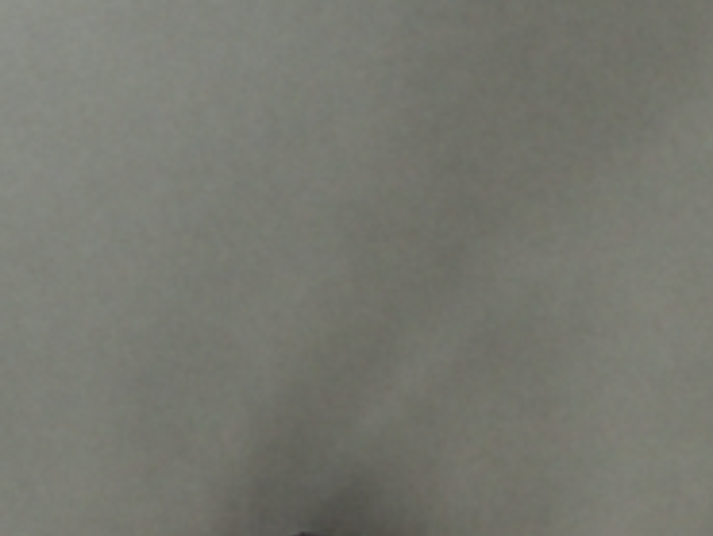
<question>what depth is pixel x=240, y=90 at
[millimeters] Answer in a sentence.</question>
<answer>The camera is separated from pixel x=240, y=90 by 122mm.</answer>
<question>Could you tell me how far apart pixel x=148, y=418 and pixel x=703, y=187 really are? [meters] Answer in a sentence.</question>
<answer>The straight-line distance between pixel x=148, y=418 and pixel x=703, y=187 is 0.044m.</answer>
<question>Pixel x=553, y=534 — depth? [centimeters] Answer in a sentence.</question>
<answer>In camera coordinates, pixel x=553, y=534 has a depth of 12.5cm.</answer>
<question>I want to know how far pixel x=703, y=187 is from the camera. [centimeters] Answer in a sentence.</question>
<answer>Looking through the camera, pixel x=703, y=187 is about 12.3cm away.</answer>
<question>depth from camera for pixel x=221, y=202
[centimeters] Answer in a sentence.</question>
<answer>The camera sees pixel x=221, y=202 at a depth of 12.3cm.</answer>
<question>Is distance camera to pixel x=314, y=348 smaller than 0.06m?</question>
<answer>nope</answer>
